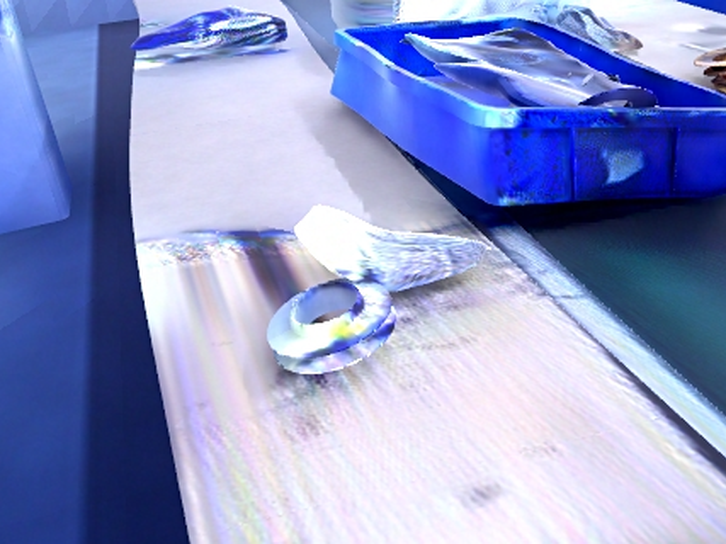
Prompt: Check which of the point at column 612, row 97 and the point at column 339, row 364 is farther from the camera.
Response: The point at column 612, row 97

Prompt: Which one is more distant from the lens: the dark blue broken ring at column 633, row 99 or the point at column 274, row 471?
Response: The dark blue broken ring at column 633, row 99

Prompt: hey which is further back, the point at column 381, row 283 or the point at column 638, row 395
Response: The point at column 381, row 283

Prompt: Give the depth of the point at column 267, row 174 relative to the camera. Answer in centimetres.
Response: About 124.5 cm

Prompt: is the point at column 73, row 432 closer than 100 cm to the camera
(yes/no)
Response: No

